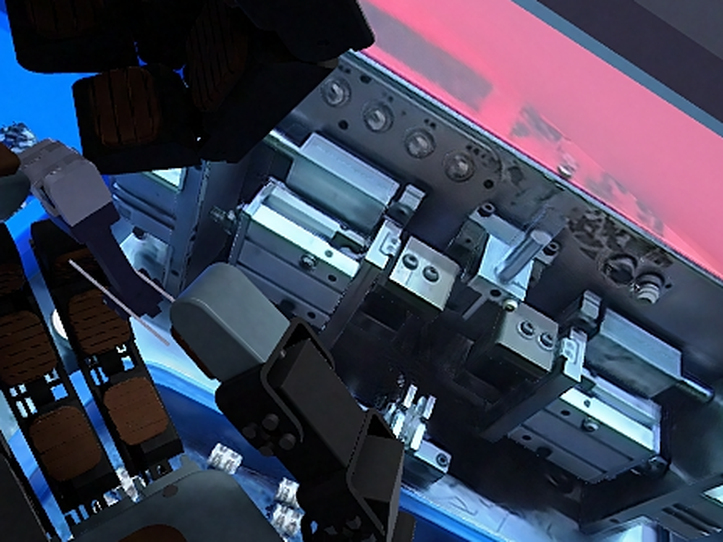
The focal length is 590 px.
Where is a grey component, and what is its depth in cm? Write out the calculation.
Location: (49, 175)
Endpoints: (39, 141), (152, 333)
Span in pixels = √((152 - 39)² + (333 - 141)²) = 223 px
Actual span ≈ 5.1 cm
Distance = focal length · actual span / span in pixels = 590 · 5.1 / 223 = 13.5 cm
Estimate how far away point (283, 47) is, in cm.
11.1
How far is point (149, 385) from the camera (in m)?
0.22
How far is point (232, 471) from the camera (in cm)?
35.1
